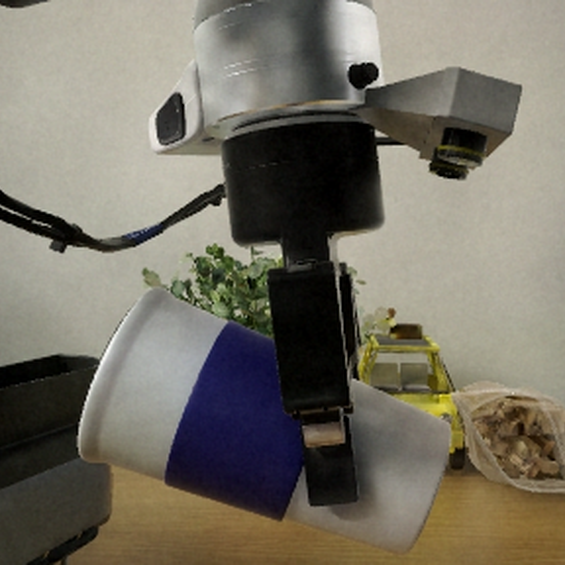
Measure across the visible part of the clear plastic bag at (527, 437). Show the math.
Actual size ≈ 10.1 cm
Edge pixels: (520, 488), (534, 388)
Size in the image = √((534 - 520)² + (488 - 388)²) = 101 px
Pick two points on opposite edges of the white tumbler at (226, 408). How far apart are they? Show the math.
Actual size ≈ 15.9 cm
Edge pixels: (98, 366), (441, 480)
Size in the image = √((441 - 98)² + (480 - 366)²) = 361 px
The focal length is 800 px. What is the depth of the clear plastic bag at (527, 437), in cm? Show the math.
Distance from the camera = focal length · actual size / size in the image = 800 · 10.1 / 101 = 80.0 cm
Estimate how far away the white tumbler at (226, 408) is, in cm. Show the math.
Distance from the camera = focal length · actual size / size in the image = 800 · 15.9 / 361 = 35.2 cm
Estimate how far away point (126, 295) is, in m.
1.01
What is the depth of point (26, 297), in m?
1.01
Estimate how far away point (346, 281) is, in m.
0.37
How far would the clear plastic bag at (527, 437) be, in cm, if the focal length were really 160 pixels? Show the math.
Distance from the camera = focal length · actual size / size in the image = 160 · 10.1 / 101 = 16.0 cm
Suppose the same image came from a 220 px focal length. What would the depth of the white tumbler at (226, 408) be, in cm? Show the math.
Distance from the camera = focal length · actual size / size in the image = 220 · 15.9 / 361 = 9.7 cm
